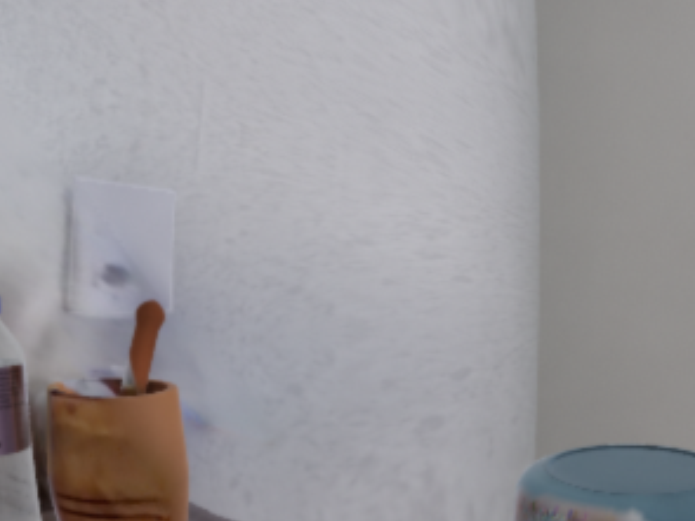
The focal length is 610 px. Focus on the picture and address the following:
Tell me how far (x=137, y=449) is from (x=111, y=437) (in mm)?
20

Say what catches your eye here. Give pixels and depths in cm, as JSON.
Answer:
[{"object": "reddish-brown utensil", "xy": [147, 328], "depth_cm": 47.2}]

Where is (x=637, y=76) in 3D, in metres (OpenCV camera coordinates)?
(0.749, -0.500, 1.433)

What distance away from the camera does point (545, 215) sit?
1568 mm

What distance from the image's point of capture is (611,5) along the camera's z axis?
1.478 m

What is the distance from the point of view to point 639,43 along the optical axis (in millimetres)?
1431

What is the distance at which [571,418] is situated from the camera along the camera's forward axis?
149.5cm

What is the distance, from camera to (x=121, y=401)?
38.4cm

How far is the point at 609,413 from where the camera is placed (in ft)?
4.714

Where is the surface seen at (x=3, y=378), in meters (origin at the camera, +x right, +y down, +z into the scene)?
(-0.228, 0.072, 0.353)

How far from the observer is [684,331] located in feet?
4.388

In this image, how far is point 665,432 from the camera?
1346mm

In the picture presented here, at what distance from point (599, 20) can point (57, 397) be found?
1612 millimetres

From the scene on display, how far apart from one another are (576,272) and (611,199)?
21.5cm
